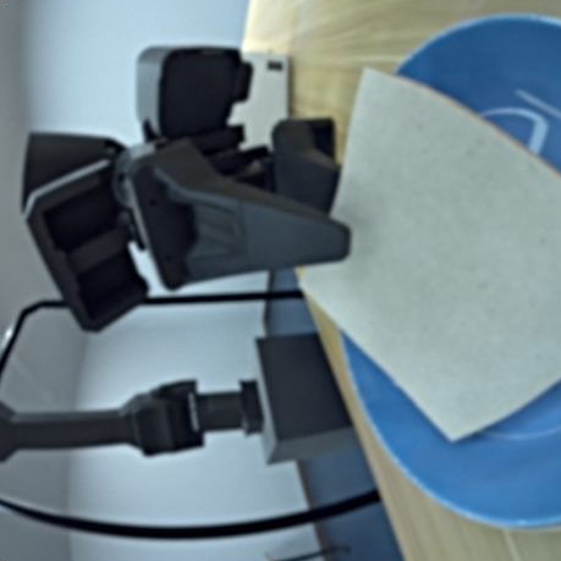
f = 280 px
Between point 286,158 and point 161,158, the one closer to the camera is point 161,158.
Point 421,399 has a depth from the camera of 10.4 centimetres.
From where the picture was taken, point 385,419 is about 13.4 centimetres away.
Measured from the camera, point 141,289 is 11.5 centimetres away.
